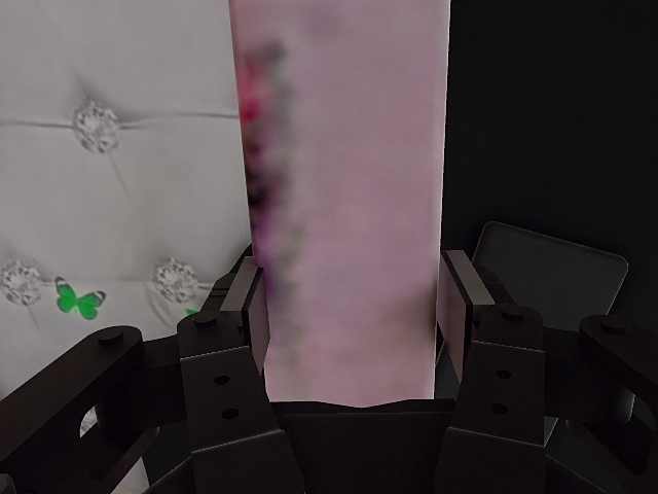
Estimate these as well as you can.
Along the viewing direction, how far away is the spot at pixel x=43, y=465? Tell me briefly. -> About 0.086 metres.
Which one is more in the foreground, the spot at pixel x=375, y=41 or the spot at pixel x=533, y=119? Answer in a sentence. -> The closer one is the spot at pixel x=375, y=41.
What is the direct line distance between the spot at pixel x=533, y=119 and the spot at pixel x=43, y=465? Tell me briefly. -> Looks like 0.246 metres.
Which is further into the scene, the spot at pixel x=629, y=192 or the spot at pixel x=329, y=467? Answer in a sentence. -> The spot at pixel x=629, y=192 lies farther out.
